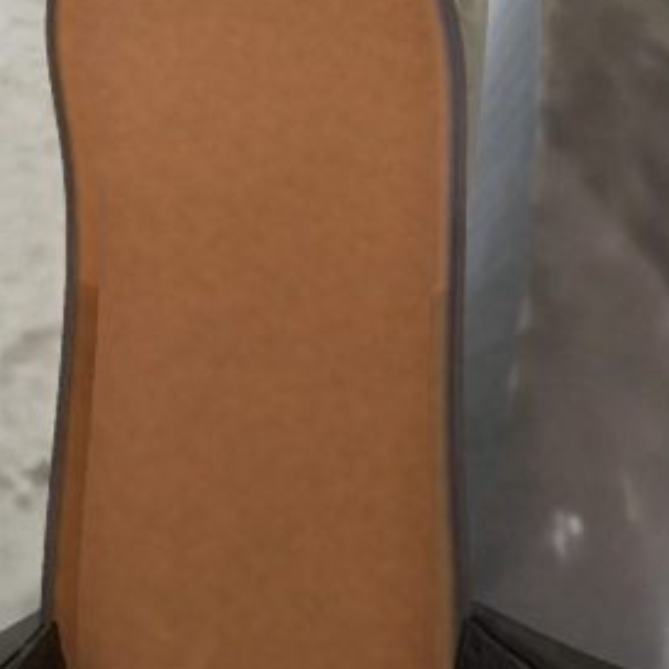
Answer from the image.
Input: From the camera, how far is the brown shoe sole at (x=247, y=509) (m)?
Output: 0.088 meters
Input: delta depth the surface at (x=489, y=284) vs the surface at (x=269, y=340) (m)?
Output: 0.105 meters
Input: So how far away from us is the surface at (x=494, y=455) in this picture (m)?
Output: 0.158 meters
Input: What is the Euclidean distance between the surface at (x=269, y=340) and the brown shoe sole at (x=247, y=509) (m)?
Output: 0.025 meters
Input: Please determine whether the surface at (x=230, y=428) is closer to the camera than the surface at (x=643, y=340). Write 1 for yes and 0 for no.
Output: 1
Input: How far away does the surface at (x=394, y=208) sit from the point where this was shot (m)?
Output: 0.103 meters
